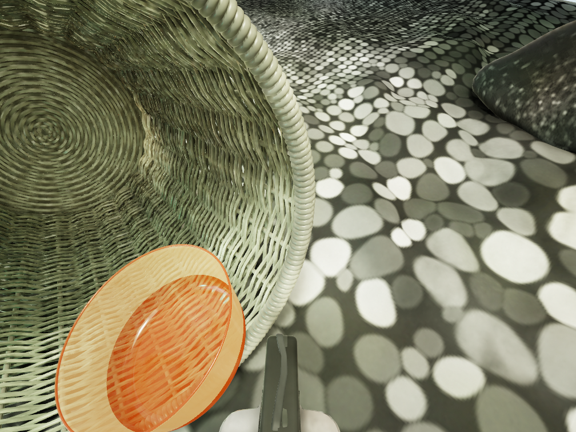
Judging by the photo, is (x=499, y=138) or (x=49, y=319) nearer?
(x=49, y=319)

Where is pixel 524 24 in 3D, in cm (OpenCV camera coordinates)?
(54.3, -43.9, 70.6)

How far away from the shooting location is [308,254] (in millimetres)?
293

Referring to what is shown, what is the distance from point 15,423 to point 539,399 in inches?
14.24

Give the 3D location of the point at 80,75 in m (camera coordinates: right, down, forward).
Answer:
(-0.205, -0.139, 0.304)

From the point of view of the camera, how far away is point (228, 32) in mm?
118

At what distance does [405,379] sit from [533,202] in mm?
261

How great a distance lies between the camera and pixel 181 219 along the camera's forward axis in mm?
294

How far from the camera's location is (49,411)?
201 mm

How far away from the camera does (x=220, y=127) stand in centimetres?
21.5

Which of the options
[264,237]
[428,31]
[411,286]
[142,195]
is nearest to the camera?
[264,237]

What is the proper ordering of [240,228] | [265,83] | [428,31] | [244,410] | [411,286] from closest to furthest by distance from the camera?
[244,410]
[265,83]
[240,228]
[411,286]
[428,31]

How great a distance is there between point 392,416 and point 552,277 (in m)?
0.203

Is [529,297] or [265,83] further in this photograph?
[529,297]

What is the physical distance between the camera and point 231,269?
243mm

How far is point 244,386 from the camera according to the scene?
216 millimetres

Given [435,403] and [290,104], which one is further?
[435,403]

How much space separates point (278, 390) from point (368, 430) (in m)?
0.152

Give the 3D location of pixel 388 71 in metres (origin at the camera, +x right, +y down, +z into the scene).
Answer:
(0.174, -0.250, 0.531)

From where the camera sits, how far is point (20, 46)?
0.896ft

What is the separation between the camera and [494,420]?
8.39 inches

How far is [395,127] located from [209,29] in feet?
1.153

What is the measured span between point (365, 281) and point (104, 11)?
0.270 metres
